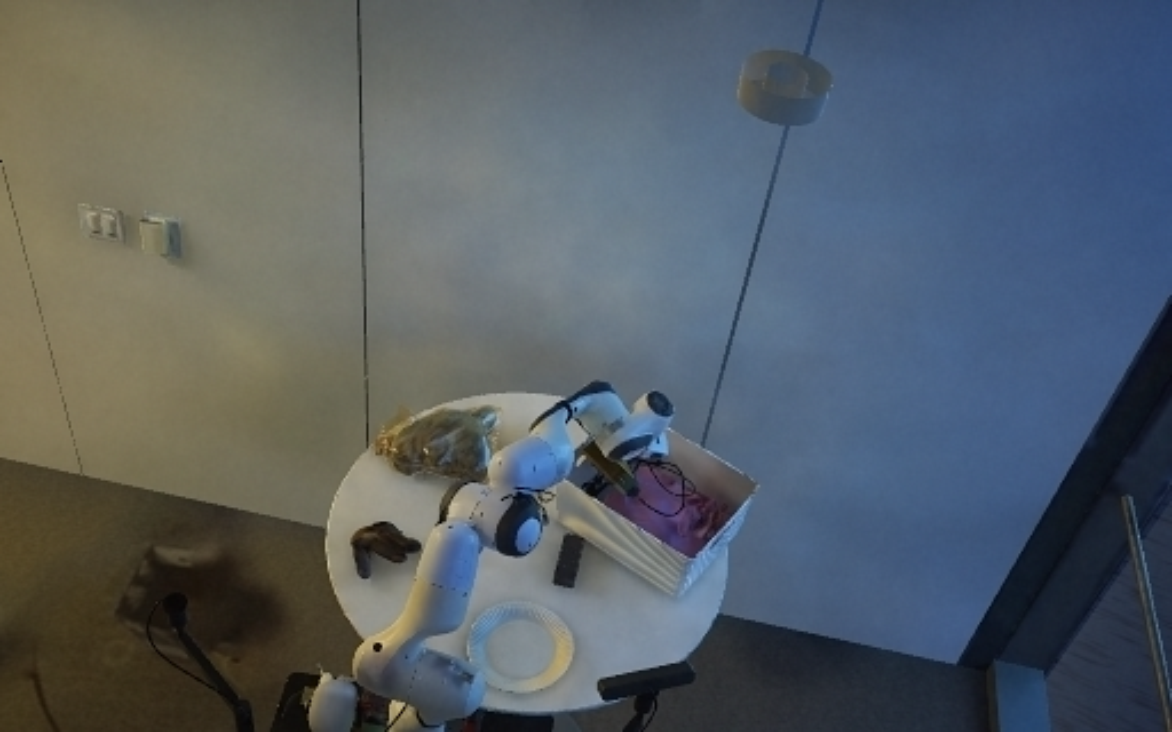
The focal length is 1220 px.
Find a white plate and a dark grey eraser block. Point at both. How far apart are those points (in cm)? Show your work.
White plate: at (513, 648), depth ~ 256.5 cm
Dark grey eraser block: at (564, 568), depth ~ 270.0 cm
Offset across the image ~ 18.0 cm
Depth offset = 270.0 - 256.5 = 13.5 cm
Distance = sqrt(offset across the image**2 + depth offset**2) = sqrt(18.0**2 + 13.5**2) = 22.5 cm
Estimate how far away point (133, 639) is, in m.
3.708
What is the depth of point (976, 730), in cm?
381.5
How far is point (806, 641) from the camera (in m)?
3.983
